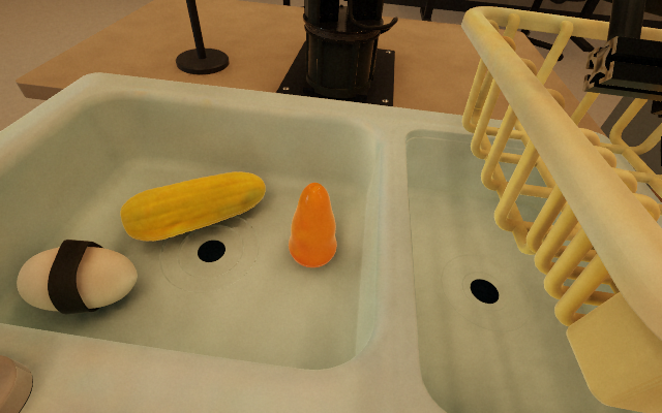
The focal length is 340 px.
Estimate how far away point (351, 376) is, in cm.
11.7
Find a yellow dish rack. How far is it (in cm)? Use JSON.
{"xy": [613, 253], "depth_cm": 5.5}
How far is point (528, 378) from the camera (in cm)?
17.1
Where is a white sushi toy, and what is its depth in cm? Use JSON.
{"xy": [54, 281], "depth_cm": 16.4}
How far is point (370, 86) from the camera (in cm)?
48.6
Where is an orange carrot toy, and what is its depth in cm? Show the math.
Position in the image: (316, 237)
Endpoints: (290, 225), (336, 225)
Size in pixels = 336 - 290 = 46 px
Physical size: about 2.7 cm
Depth = focal length * physical size / size in pixels = 340 * 2.7 / 46 = 20.0 cm
